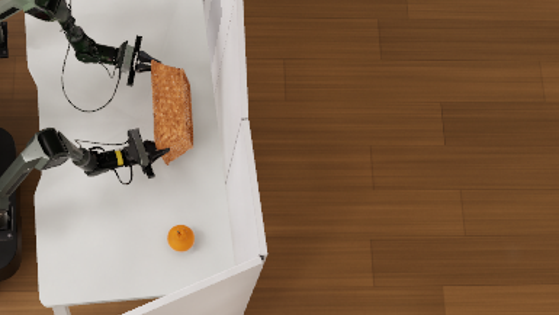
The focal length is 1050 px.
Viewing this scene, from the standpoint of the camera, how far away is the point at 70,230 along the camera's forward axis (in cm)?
317.3

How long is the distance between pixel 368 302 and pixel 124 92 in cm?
127.8

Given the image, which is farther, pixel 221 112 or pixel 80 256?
pixel 221 112

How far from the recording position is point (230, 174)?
3236 millimetres

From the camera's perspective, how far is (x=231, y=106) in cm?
316.1

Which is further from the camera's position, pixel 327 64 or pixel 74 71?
pixel 327 64

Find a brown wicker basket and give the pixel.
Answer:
[169,97]

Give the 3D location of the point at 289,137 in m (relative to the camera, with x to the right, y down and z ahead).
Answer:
(0.040, -0.081, 4.192)

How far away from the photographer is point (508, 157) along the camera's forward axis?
14.001 ft

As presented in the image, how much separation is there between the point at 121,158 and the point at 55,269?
38.9cm

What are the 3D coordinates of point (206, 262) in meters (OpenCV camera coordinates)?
(-0.222, 0.320, 3.183)

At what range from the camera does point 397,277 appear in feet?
13.17

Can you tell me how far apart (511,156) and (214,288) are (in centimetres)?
190.4

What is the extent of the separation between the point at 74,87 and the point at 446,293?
1.64 metres

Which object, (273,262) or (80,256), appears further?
(273,262)

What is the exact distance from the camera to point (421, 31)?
445.0 cm

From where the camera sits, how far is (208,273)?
10.399 ft

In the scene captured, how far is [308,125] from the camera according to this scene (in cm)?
422.1
